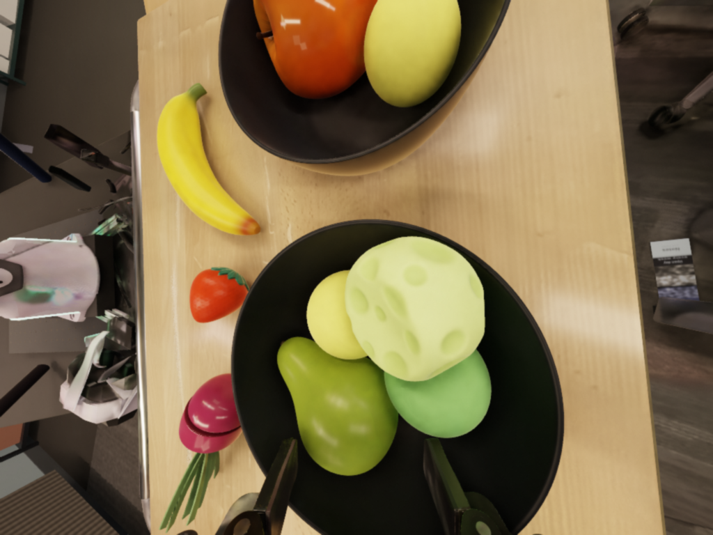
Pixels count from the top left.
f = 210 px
Would you say the yellow rounded toy located at x=406, y=75 or the yellow banana located at x=189, y=152 is farther from the camera? Answer in a sentence.
The yellow banana is further.
teleop here, will the pale green ball located at x=413, y=321 fit between the pads at 6 inches open?
Yep
Depth reading at the red onion located at x=198, y=464? Tell me briefly.
7.3 inches.
Nearer to camera: the red toy fruit located at x=216, y=285, or the pale green ball located at x=413, y=321? Answer in a sentence.
It looks like the pale green ball is nearer.
The pale green ball located at x=413, y=321 and the red onion located at x=198, y=464: distance? Tell me briefly.
Just about 9.8 inches.
